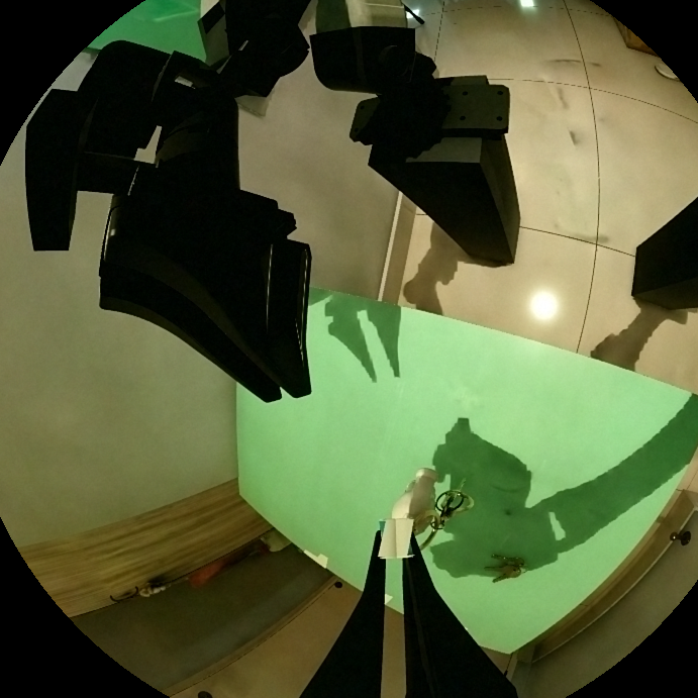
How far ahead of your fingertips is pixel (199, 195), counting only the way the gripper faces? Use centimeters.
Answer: It's 4.1 centimeters.
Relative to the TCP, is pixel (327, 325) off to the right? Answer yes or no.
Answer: no
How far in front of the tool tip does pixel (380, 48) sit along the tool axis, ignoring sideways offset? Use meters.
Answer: That'd be 0.128 meters.
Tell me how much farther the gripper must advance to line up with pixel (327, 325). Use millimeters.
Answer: 271 millimeters from the fingertips.
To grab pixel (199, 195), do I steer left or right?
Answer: Left!
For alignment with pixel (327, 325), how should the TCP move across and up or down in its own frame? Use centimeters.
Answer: Move 6.0 centimeters to the left and 1.6 centimeters up.
